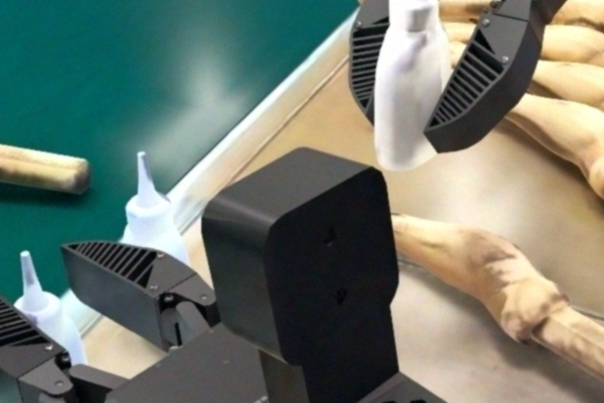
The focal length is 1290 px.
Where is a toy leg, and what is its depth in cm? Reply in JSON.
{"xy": [596, 152], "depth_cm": 69.6}
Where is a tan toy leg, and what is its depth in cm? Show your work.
Pixel: (545, 304)
Edges: (508, 335), (550, 280)
Span in the image = √((550 - 508)² + (335 - 280)²) = 69 px
Physical span ≈ 3.2 cm
Depth = focal length × physical span / span in the image = 1290 × 3.2 / 69 = 59.8 cm
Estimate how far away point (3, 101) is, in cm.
84.0
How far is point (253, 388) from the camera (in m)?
0.434
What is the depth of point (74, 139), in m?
0.796
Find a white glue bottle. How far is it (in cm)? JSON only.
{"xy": [411, 69], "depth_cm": 54.4}
